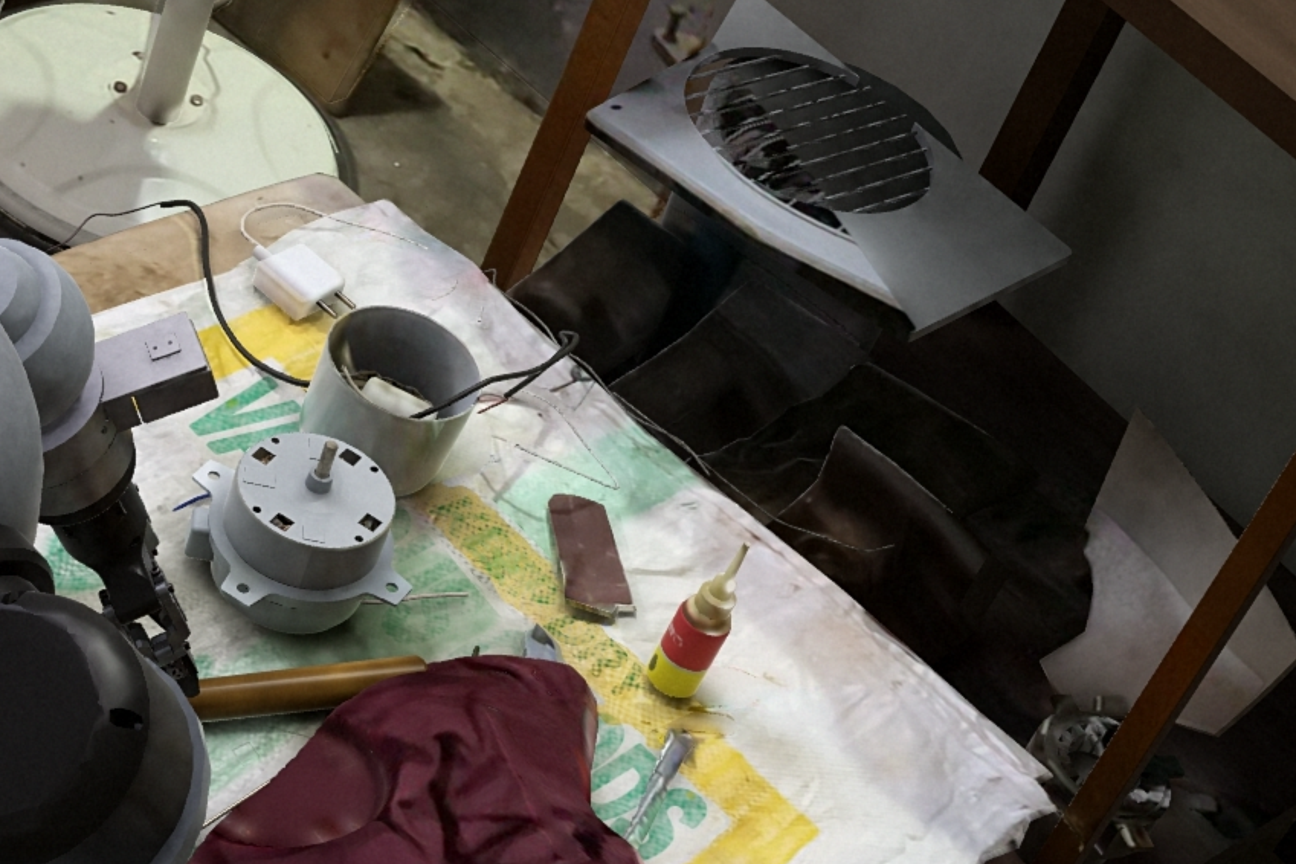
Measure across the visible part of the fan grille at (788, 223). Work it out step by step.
True span ≈ 28.6 cm
Edge pixels: (666, 68), (878, 337)
Span in pixels = sqrt((878 - 666)^2 + (337 - 68)^2) = 342 px
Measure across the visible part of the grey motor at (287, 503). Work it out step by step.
True span ≈ 10.1 cm
Edge pixels: (230, 484), (387, 537)
Span in pixels = sqrt((387 - 230)^2 + (537 - 484)^2) = 166 px
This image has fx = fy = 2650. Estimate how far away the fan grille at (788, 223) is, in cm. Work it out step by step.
Depth = focal length * true span / span in pixels = 2650 * 28.6 / 342 = 221.6 cm
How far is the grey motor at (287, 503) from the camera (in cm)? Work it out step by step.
Depth = focal length * true span / span in pixels = 2650 * 10.1 / 166 = 161.2 cm
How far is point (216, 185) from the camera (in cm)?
245.1
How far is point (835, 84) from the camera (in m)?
2.186
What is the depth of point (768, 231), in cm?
196.9
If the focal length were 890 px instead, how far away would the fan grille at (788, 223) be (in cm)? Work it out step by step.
Depth = focal length * true span / span in pixels = 890 * 28.6 / 342 = 74.4 cm
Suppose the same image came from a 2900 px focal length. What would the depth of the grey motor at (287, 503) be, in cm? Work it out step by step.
Depth = focal length * true span / span in pixels = 2900 * 10.1 / 166 = 176.4 cm
